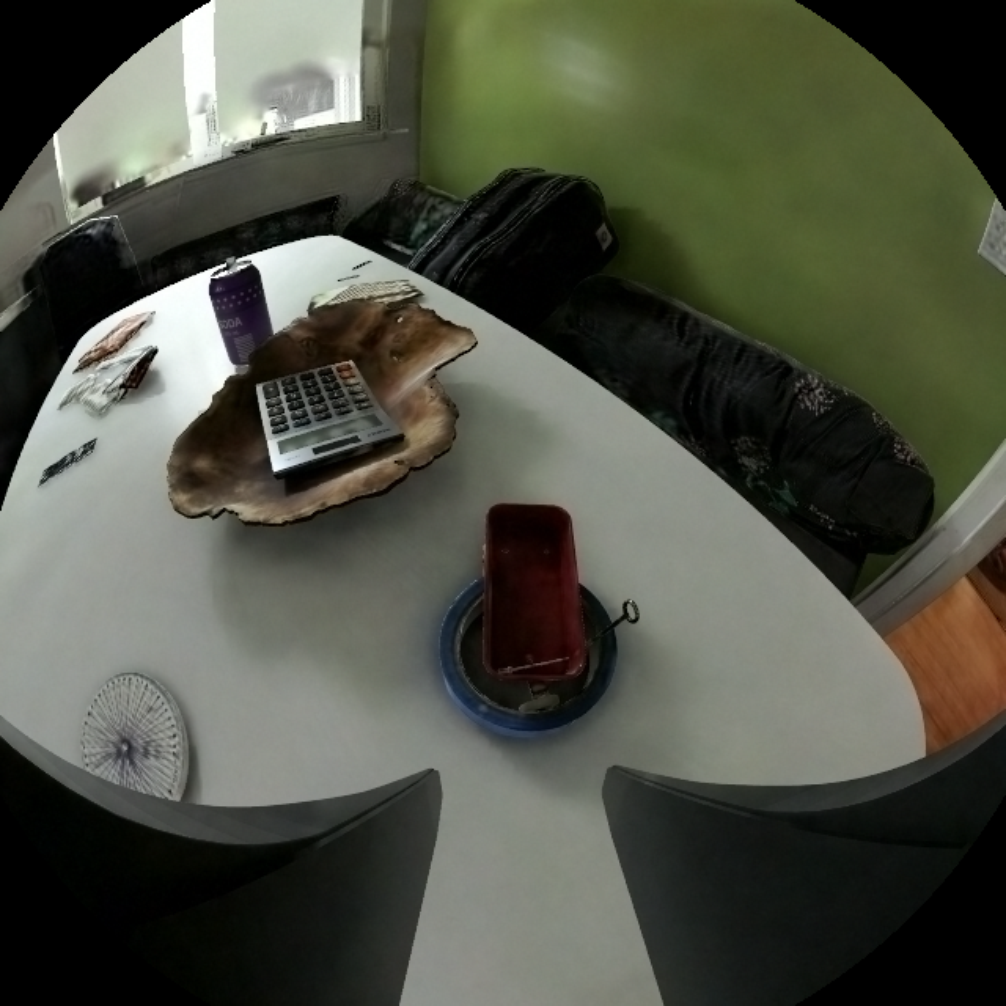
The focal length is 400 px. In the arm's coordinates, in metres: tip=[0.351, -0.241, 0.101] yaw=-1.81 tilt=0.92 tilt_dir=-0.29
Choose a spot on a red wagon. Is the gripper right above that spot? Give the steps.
Red wagon: at (550, 598)
Where the gripper would land: (496, 782)
Gap right in the picture ≈ 0.027 m
Gap up in the picture ≈ 0.098 m
Picture right, in the arm's axes = (cos(yaw), sin(yaw)) = (cos(-1.81), sin(-1.81)) = (-0.237, -0.972)
Picture up, in the arm's axes = (-sin(yaw), cos(yaw)) = (0.972, -0.237)
Move = gap right × picture right + gap up × picture up = 0.027 × (-0.237, -0.972) + 0.098 × (0.972, -0.237) = (0.089, -0.049) m
Goal = tip + move = (0.351, -0.241) + (0.089, -0.049) = (0.440, -0.290) m
Length of the move = √(0.089² + (-0.049)²) = 0.102 m
Lined up (within 0.02 m)? 0.102 ≥ 0.02, so no
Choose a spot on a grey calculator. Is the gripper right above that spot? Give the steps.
Grey calculator: at (319, 428)
Where the gripper would land: (496, 782)
Gap right in the picture ≈ -0.141 m
Gap up in the picture ≈ 0.225 m
Picture right, in the arm's axes = (cos(yaw), sin(yaw)) = (cos(-1.81), sin(-1.81)) = (-0.237, -0.972)
Picture up, in the arm's axes = (-sin(yaw), cos(yaw)) = (0.972, -0.237)
Move = gap right × picture right + gap up × picture up = -0.141 × (-0.237, -0.972) + 0.225 × (0.972, -0.237) = (0.252, 0.084) m
Goal = tip + move = (0.351, -0.241) + (0.252, 0.084) = (0.603, -0.157) m
Length of the move = √(0.252² + 0.084²) = 0.266 m
Lined up (within 0.02 m)? 0.266 ≥ 0.02, so no
